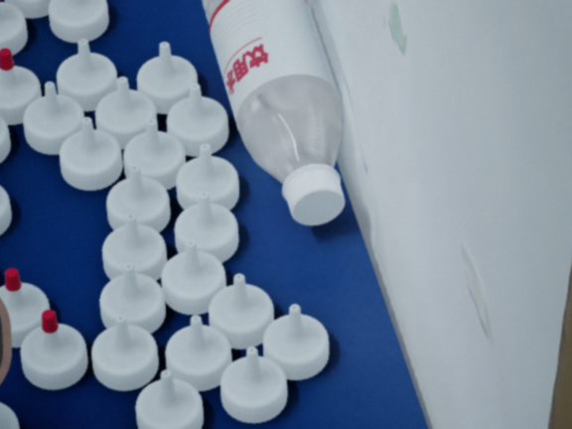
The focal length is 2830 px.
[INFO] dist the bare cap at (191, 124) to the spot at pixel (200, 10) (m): 0.10
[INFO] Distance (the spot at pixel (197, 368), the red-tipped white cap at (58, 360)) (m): 0.07
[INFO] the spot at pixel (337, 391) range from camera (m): 1.41
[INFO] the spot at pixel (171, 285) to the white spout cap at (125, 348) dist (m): 0.05
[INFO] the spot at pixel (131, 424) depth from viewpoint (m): 1.40
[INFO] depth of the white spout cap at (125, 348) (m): 1.41
